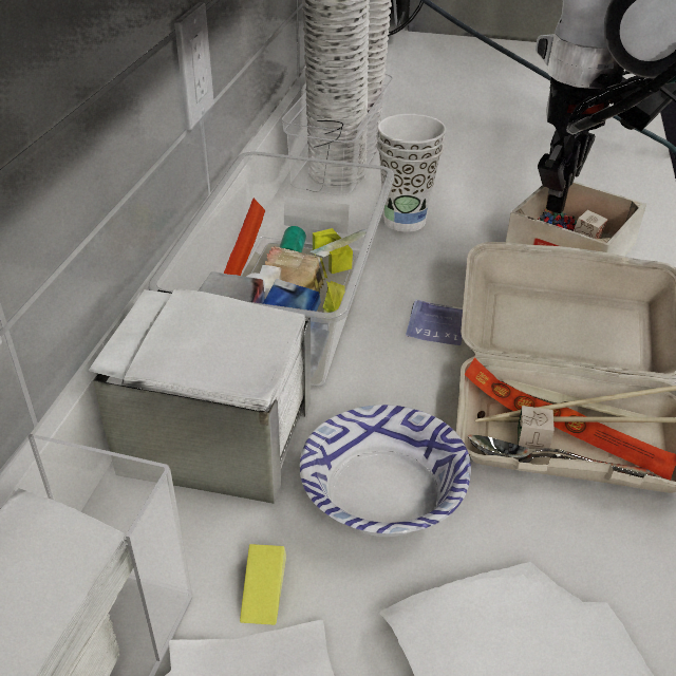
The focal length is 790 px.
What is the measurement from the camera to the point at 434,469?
2.405 feet

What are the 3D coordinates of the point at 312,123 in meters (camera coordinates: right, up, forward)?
(-0.037, 0.311, 1.142)

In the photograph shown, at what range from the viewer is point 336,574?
65.9 cm

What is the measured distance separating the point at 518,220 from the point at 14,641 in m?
0.772

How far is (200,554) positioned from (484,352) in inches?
14.16

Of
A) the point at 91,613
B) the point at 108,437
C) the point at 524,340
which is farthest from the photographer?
the point at 524,340

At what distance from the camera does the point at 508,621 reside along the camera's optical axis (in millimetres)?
611

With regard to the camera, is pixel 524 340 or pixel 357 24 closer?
pixel 524 340

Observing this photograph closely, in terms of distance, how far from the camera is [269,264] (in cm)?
95.7

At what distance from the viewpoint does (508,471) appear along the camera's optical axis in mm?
751

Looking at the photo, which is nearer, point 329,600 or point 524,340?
point 329,600

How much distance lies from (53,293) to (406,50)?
1.240 metres

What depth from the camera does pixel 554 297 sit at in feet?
3.038

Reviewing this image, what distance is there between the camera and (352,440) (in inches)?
29.46

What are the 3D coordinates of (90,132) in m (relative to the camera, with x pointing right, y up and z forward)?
(-0.205, 0.170, 0.652)

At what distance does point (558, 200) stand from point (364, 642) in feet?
2.160

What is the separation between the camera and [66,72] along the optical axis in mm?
603
